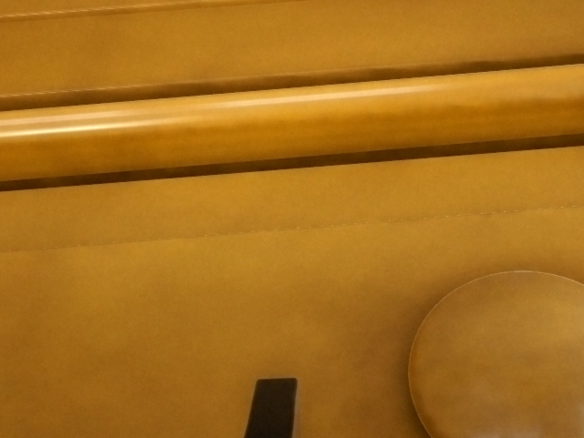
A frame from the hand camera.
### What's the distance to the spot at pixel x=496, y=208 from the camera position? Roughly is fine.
Roughly 22cm from the viewpoint.

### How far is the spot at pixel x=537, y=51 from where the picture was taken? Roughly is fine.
26cm.

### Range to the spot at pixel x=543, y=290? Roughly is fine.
18cm or so.

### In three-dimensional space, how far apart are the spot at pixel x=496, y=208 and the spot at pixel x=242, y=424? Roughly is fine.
About 8cm, straight-line.

